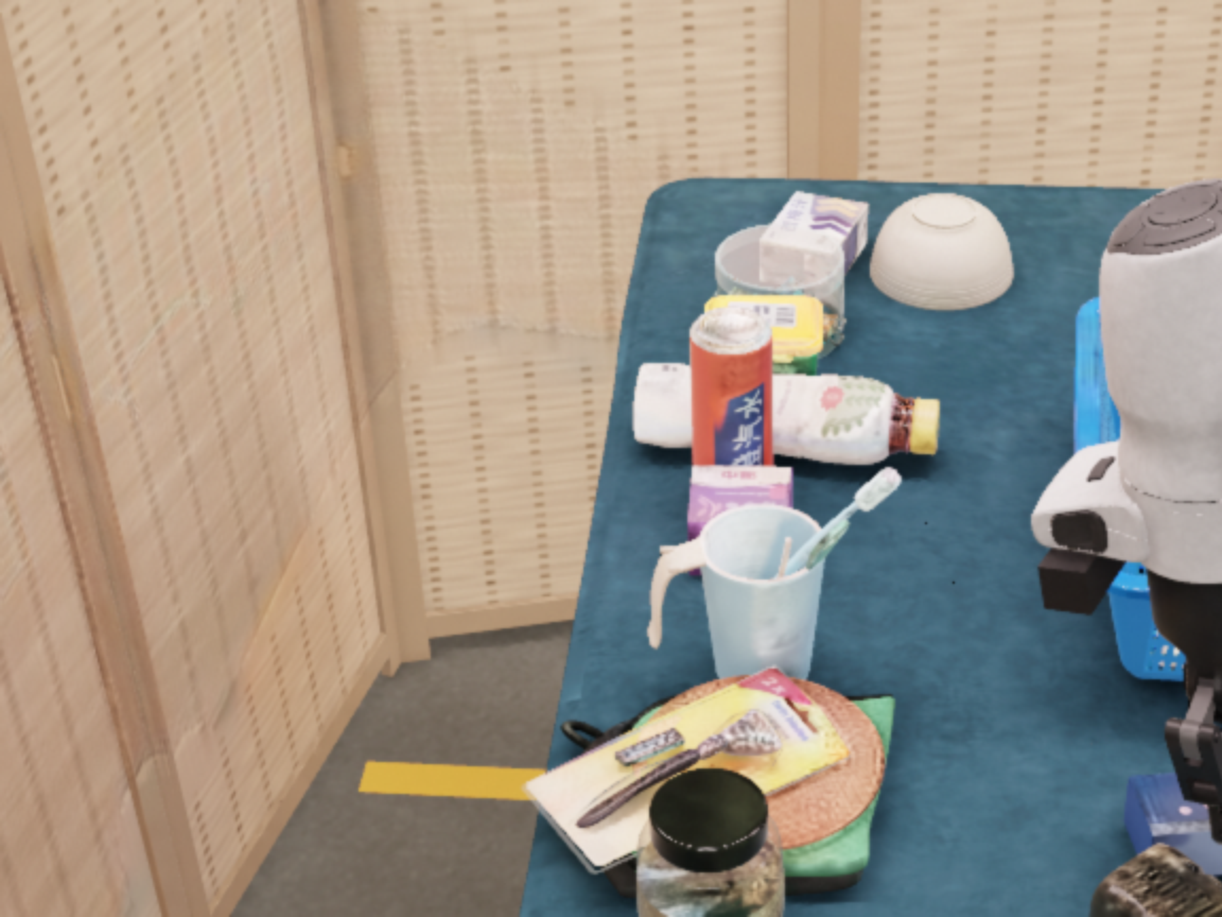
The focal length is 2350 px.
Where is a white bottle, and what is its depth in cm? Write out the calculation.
Location: (862, 419)
Endpoints: (843, 376), (843, 462)
Span in pixels = 462 - 376 = 86 px
Actual span ~ 6.2 cm
Distance from the camera = focal length * actual span / span in pixels = 2350 * 6.2 / 86 = 169.4 cm
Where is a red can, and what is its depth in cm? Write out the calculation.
Location: (737, 395)
Endpoints: (730, 305), (730, 466)
Span in pixels = 466 - 305 = 161 px
Actual span ~ 11.1 cm
Distance from the camera = focal length * actual span / span in pixels = 2350 * 11.1 / 161 = 162.0 cm
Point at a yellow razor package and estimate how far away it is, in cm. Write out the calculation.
Location: (756, 746)
Endpoints: (554, 829), (818, 708)
Span in pixels = sqrt((818 - 554)**2 + (829 - 708)**2) = 290 px
Actual span ~ 18.1 cm
Distance from the camera = focal length * actual span / span in pixels = 2350 * 18.1 / 290 = 146.7 cm
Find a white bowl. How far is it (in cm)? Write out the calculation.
Location: (915, 260)
Endpoints: (874, 251), (1009, 251)
Span in pixels = 1009 - 874 = 135 px
Actual span ~ 10.9 cm
Distance from the camera = focal length * actual span / span in pixels = 2350 * 10.9 / 135 = 189.7 cm
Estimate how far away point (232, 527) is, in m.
2.261
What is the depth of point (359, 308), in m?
2.443
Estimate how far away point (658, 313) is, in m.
1.881
